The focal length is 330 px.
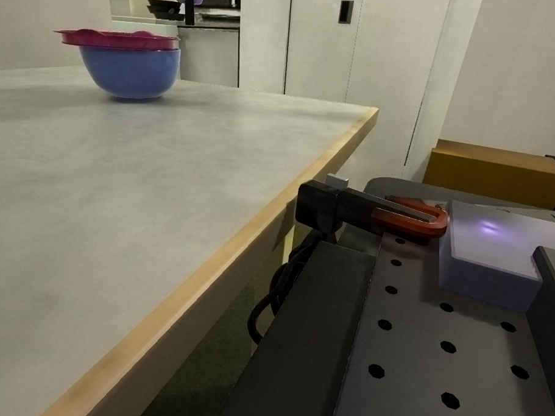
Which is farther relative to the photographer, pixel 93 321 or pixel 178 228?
pixel 178 228

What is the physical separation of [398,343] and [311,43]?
198.3 cm

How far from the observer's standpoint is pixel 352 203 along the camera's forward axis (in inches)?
8.80

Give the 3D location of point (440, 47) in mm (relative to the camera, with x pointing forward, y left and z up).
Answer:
(1637, -780, 769)

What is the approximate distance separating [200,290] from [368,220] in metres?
0.12

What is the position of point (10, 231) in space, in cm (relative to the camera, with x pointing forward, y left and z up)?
(18.4, 15.1, -1.3)

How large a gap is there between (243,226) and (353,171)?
1.92 m

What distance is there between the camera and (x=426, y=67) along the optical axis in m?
1.69

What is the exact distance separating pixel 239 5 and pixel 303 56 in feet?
2.13

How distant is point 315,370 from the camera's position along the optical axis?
0.13 meters

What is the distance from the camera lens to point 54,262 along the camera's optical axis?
0.16 metres

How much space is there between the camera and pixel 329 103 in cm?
63.2

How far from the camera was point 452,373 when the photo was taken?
12.5 centimetres

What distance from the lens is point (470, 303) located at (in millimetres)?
161

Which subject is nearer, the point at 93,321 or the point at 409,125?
the point at 93,321

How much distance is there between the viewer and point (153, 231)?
0.645 feet

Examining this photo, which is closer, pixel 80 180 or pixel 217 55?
pixel 80 180
